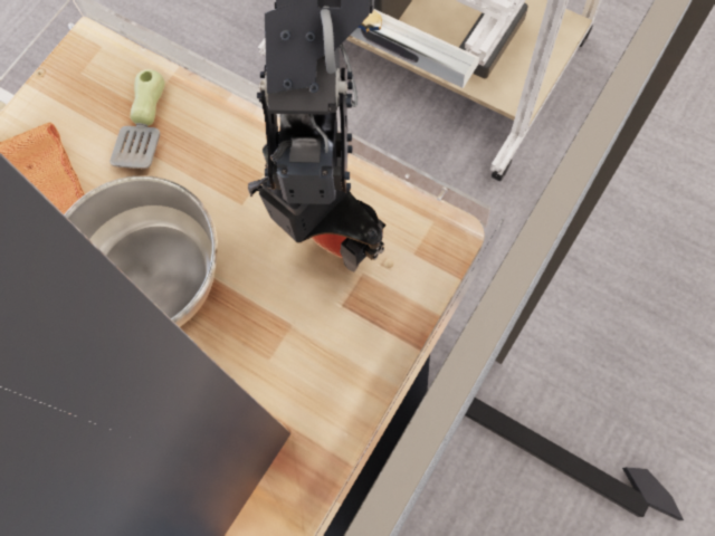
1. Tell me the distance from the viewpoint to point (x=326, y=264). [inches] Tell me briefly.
Estimated at 22.1 inches.
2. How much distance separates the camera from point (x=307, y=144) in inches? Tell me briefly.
Looks like 16.0 inches.
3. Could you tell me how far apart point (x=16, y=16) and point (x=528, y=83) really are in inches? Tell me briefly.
Close to 38.1 inches.
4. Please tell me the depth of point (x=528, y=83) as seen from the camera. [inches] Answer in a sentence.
I'd say 41.3 inches.
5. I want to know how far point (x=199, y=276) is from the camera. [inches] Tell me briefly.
22.1 inches from the camera.
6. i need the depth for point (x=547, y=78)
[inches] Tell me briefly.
47.1 inches, roughly.
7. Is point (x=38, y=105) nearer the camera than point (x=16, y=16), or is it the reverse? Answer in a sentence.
Point (x=38, y=105) is closer.
